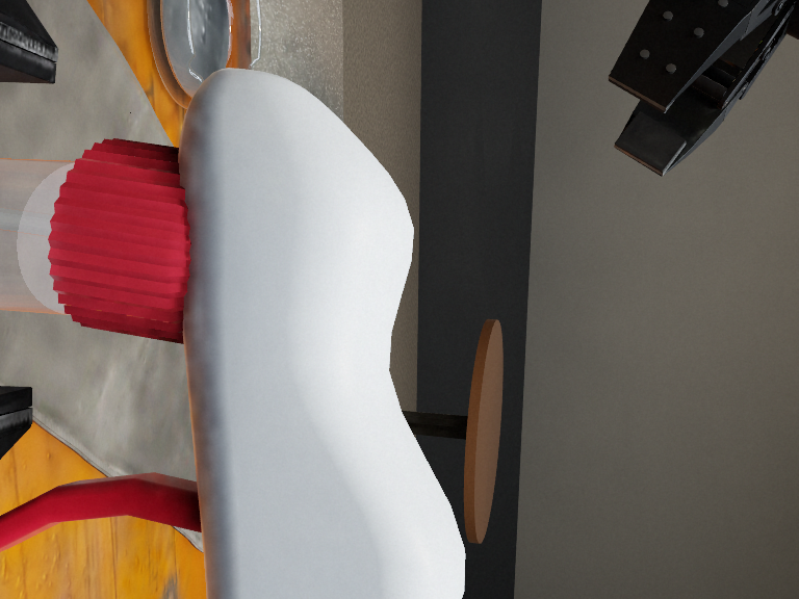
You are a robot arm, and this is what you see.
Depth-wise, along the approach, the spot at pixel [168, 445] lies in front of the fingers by 37 cm.
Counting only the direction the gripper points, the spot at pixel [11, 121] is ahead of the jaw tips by 21 cm.
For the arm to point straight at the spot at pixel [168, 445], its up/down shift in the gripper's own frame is 10 cm down.
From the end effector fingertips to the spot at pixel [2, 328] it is 24 cm.
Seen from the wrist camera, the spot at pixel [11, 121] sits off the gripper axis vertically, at 6 cm up.
